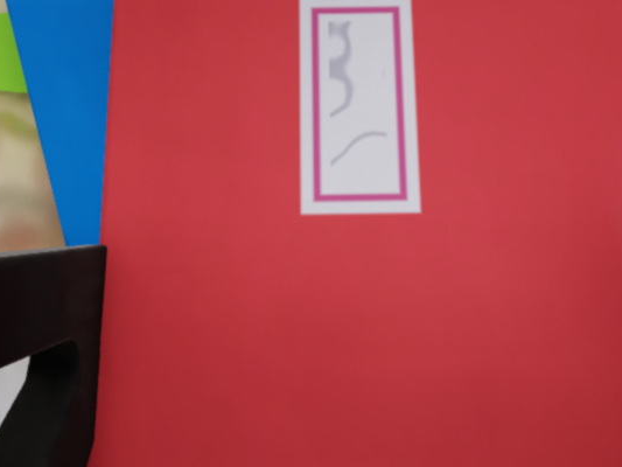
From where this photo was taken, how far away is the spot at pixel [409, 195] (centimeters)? 8.8
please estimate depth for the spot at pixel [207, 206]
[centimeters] 8.8
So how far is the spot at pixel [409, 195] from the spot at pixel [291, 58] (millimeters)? 25
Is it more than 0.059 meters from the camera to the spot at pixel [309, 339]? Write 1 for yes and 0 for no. 1
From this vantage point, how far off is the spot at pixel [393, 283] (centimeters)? 8.6
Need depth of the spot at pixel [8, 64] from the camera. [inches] 8.3
